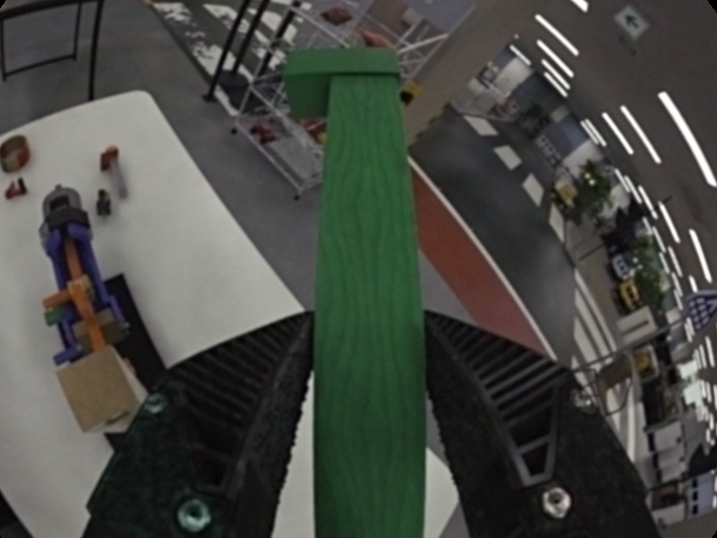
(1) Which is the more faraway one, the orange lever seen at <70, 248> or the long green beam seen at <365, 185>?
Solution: I think the orange lever.
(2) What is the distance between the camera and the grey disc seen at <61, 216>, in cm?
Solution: The grey disc seen at <61, 216> sits about 22.8 centimeters away.
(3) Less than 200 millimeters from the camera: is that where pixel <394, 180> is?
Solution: Yes.
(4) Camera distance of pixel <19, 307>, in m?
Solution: Maybe 0.242 meters.
